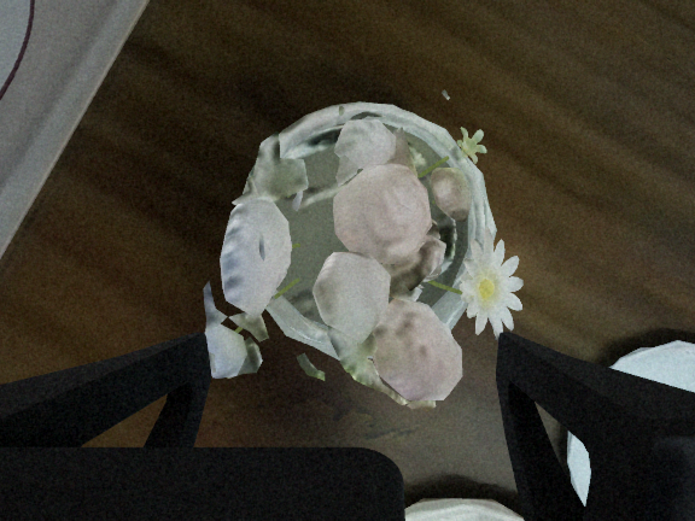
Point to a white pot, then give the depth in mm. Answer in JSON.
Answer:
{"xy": [407, 222], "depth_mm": 179}

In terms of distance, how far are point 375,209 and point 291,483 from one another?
0.117 metres

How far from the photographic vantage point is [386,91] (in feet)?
0.964

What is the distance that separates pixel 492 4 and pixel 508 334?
215 mm

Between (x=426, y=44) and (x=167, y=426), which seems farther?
(x=426, y=44)

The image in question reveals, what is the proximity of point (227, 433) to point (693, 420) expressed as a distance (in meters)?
0.260

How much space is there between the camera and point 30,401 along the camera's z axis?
8.6cm

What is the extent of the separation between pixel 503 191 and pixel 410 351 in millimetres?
146

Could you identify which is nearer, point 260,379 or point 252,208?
point 252,208

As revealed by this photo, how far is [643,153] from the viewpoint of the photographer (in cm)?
28.5

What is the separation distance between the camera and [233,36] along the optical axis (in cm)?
29.9

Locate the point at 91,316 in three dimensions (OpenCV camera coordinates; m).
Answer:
(-0.131, 0.029, 0.304)

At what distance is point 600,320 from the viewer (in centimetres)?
28.6

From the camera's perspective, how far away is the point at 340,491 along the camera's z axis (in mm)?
63

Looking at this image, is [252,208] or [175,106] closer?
[252,208]

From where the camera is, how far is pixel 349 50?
295 millimetres

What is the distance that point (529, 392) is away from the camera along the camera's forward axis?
11.8 centimetres

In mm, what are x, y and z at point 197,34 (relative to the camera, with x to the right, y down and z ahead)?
(-77, -116, 301)
